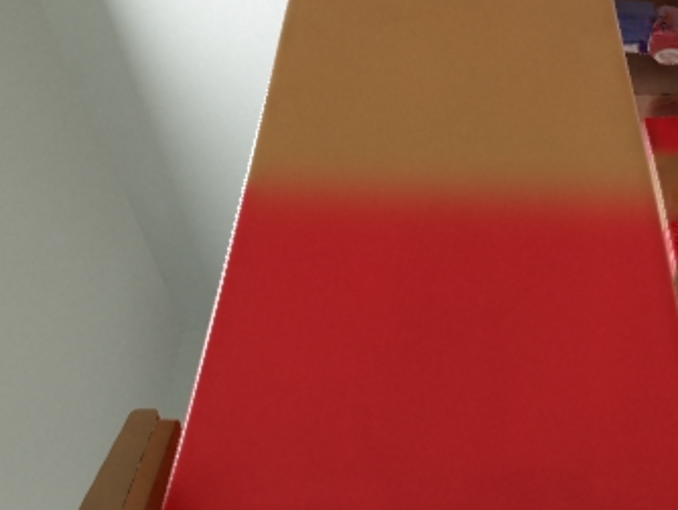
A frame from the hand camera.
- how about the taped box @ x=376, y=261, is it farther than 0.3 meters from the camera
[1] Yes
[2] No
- [2] No
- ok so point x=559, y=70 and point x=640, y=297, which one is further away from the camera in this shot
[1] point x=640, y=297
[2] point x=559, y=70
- [2] point x=559, y=70
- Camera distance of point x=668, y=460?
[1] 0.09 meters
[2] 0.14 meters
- [1] 0.09 meters
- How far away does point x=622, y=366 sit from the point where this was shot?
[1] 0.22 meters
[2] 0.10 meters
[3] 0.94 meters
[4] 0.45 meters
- [2] 0.10 meters
